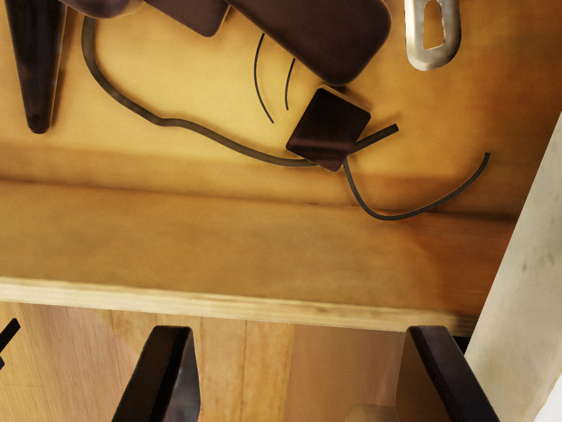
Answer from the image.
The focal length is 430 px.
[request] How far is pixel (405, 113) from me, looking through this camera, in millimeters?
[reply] 222
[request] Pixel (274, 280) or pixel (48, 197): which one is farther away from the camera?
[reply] pixel (48, 197)
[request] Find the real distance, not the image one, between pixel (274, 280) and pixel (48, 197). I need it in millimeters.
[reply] 136
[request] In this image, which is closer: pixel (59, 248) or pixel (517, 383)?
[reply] pixel (517, 383)
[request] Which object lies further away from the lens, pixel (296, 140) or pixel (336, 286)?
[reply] pixel (296, 140)
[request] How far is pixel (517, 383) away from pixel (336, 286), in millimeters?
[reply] 82
